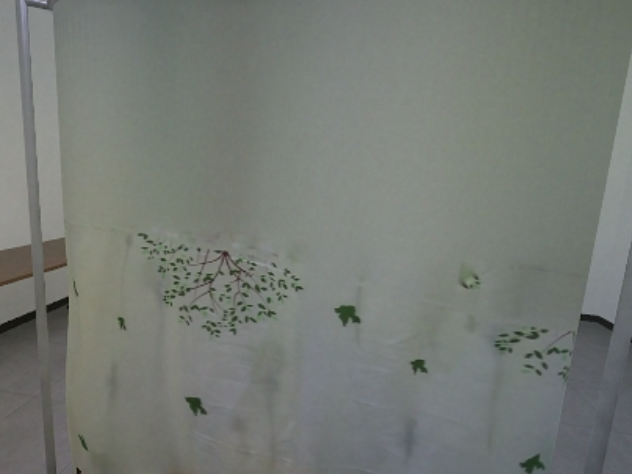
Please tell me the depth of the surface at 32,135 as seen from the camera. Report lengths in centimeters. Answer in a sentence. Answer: The camera is 66.6 centimetres from the surface at 32,135.
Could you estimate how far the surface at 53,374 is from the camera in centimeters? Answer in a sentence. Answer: Its depth is about 227.0 centimetres.
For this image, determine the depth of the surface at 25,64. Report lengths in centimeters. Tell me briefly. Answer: Roughly 63.9 centimetres from the viewpoint.
